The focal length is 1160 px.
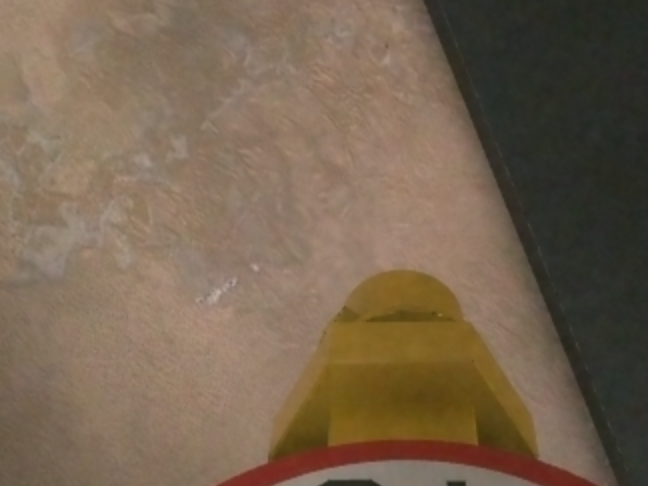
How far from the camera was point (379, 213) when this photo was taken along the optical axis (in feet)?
1.05

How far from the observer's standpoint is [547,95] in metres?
0.34

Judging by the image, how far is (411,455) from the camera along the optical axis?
0.339 feet

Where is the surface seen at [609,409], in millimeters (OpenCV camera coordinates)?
(83, 48, 334)

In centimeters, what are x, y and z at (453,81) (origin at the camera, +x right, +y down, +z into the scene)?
(3.7, -4.6, 33.5)

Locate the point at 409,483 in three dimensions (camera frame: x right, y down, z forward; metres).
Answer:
(0.007, 0.021, 0.100)

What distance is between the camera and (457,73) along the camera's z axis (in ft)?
1.09

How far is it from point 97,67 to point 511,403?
0.20 m

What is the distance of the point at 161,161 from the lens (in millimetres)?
298

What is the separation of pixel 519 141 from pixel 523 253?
0.106 ft

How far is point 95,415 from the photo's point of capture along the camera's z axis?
28.2 centimetres

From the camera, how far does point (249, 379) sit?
0.982 feet

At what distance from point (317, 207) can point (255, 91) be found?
0.03 meters

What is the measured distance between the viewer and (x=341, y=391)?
0.368 ft

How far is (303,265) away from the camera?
310 millimetres
